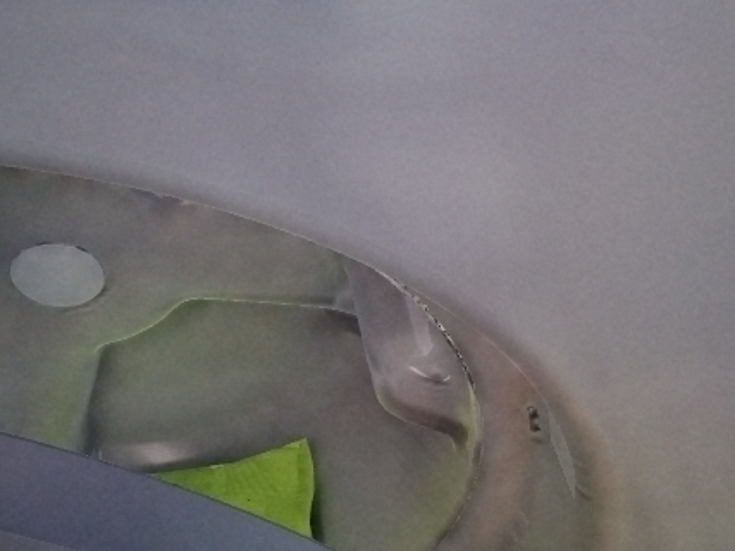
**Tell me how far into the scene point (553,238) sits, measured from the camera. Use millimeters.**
141 mm

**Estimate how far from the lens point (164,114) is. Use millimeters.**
118 mm

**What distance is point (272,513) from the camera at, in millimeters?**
325 mm

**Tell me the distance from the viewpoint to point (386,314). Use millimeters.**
262 mm

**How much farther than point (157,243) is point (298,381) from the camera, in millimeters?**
72 mm

